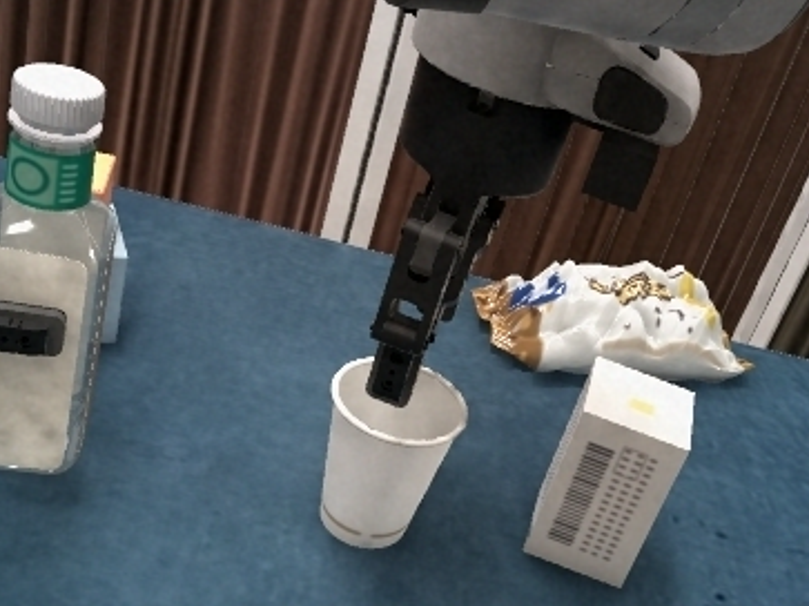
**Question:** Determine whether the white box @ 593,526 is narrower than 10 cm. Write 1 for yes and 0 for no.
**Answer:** 1

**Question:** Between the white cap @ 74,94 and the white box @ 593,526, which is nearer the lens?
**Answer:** The white cap.

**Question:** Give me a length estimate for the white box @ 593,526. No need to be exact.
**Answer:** 12 cm.

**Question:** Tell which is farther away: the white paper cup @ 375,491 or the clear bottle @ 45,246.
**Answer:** The white paper cup.

